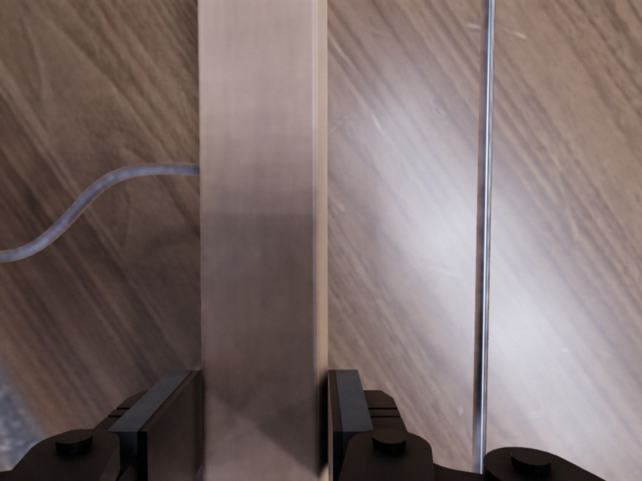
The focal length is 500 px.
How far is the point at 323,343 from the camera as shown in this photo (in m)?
0.109

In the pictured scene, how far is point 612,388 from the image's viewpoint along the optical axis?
0.199 metres

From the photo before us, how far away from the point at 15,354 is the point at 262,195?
0.512 ft

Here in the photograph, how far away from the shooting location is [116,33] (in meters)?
0.197

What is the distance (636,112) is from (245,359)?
0.181 meters

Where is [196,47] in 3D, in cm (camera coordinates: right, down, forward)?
(-4.9, -7.5, 19.7)

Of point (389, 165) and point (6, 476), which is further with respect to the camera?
point (389, 165)

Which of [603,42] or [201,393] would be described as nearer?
[201,393]

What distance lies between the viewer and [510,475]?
0.212 feet

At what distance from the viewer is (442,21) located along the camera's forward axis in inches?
7.71

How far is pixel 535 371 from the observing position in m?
0.199

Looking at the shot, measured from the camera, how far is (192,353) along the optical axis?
0.201 metres

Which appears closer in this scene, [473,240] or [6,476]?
[6,476]

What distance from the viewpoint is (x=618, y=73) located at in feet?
0.642

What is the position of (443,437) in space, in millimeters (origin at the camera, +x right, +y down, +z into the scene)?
(49, 79, 201)

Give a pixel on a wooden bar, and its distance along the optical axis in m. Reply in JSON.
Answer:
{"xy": [254, 262], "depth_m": 0.106}

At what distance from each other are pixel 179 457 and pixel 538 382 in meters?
0.153

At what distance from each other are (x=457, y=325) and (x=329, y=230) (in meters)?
0.063
